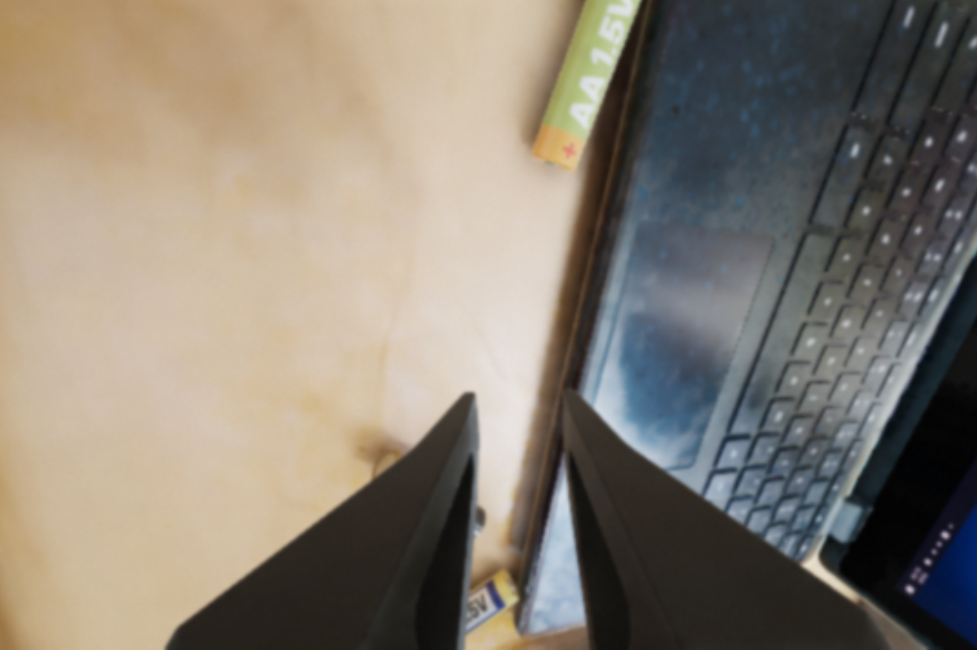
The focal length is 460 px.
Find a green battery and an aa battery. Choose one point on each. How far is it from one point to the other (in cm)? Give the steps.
Green battery: at (576, 75), depth: about 12.8 cm
Aa battery: at (489, 596), depth: about 20.3 cm
Offset across the image: about 19.3 cm
Depth offset = 20.3 - 12.8 = 7.5 cm
Total distance = sqrt(offset across the image^2 + depth offset^2) = sqrt(19.3^2 + 7.5^2) = 20.7 cm
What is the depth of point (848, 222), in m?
0.183
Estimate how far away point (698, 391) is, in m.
0.193
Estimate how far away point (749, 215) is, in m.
0.165
